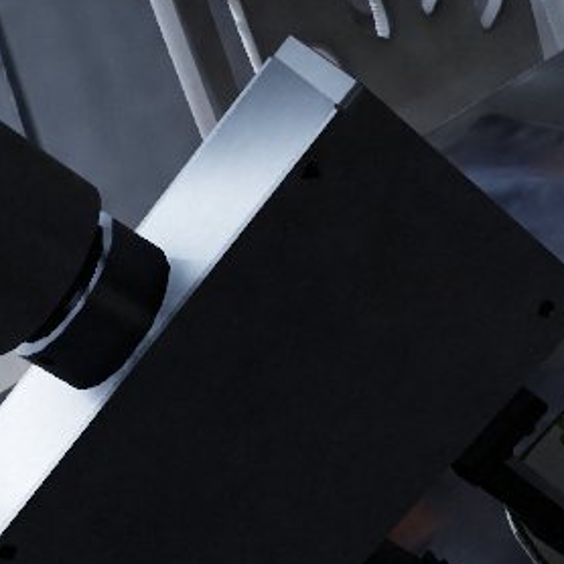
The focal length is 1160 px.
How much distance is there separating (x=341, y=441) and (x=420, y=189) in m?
0.060

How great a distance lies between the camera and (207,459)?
0.833ft

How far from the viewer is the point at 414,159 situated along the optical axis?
241mm

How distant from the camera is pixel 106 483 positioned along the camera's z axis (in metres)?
0.248

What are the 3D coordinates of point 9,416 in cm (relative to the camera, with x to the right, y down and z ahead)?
(-6.5, 3.2, 27.4)

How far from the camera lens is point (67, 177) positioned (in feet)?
0.778

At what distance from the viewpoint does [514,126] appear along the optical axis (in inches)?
29.19

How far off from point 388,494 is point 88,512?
0.072 m

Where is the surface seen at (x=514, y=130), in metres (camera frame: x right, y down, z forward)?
(0.143, -0.092, 0.738)

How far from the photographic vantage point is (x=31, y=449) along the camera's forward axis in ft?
0.838

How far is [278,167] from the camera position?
0.237 metres

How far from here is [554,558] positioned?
0.355 meters

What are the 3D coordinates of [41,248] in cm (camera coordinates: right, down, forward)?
(-4.6, -0.6, 22.6)

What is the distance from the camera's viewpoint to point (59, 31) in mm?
1267
